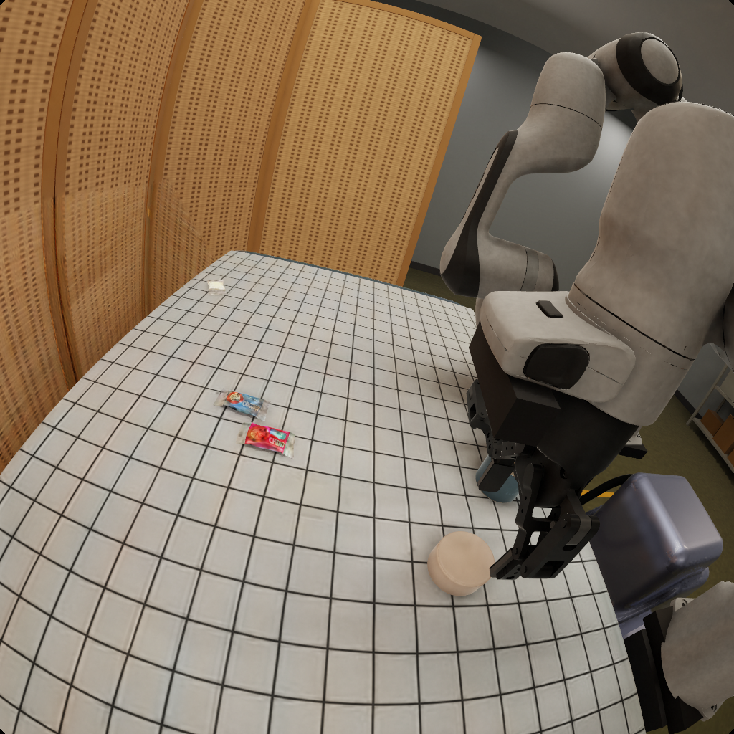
**How much farther than the spot at (128, 558) is the spot at (35, 147) from the camera? In centimetres, please.**
That's about 9.9 centimetres.

**Estimate the distance from the camera to the blue wrapped candy near (256, 406). In centimetres, please.**
It's roughly 42.6 centimetres from the lens.

**What distance separates the red wrapped candy near (256, 439) from the camera? In centimetres, please.**
Roughly 38.0 centimetres from the viewpoint.

**From this vantage point, how far off is the spot at (404, 207)? In centimetres, please.**
Around 135.6 centimetres.

**the depth at the spot at (369, 644)? In centimetres, please.**
Roughly 23.0 centimetres.

**What's the depth of the spot at (170, 78) in this frame? In centimetres, please.**
That's 67.5 centimetres.

**Compute the depth of the spot at (617, 523) in camera coordinates. In centimetres, please.**
Maybe 47.4 centimetres.

